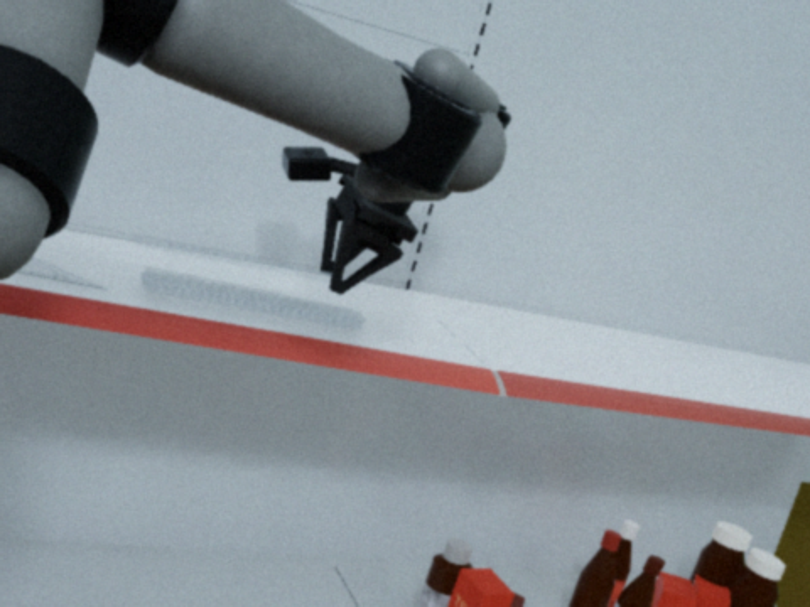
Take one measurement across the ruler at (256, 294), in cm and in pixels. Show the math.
Physical size ≈ 22.3 cm
Opposite edges: (147, 271), (364, 317)
Size in the image = sqrt((364 - 147)^2 + (317 - 271)^2) = 222 px
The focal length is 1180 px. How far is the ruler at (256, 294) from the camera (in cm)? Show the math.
Distance = focal length * physical size / size in the image = 1180 * 22.3 / 222 = 118.5 cm
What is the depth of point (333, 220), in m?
1.222
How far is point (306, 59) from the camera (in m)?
0.727
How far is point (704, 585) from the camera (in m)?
1.558
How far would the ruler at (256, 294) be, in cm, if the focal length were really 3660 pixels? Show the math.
Distance = focal length * physical size / size in the image = 3660 * 22.3 / 222 = 367.6 cm
